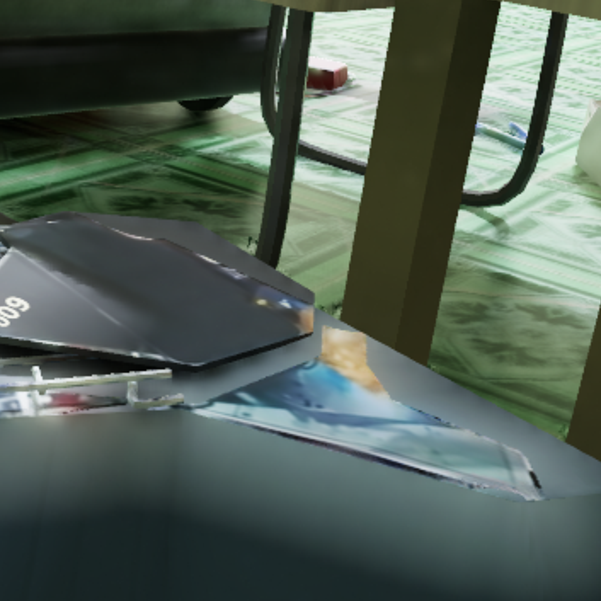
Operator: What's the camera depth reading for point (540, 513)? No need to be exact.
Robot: It's roughly 44 centimetres from the lens.
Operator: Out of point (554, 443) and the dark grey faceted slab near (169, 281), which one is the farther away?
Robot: The dark grey faceted slab near (169, 281).
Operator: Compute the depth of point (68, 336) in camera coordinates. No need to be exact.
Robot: About 49 centimetres from the camera.
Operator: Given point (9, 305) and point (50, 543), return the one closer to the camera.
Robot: Pretty sure it's point (50, 543).
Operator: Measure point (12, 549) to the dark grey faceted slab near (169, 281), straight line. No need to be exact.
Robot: Approximately 18 centimetres.
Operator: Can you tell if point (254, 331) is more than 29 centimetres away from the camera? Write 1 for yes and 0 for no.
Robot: 1
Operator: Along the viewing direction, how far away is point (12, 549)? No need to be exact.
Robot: About 42 centimetres.
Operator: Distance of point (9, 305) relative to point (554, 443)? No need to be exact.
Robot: I'd say 22 centimetres.
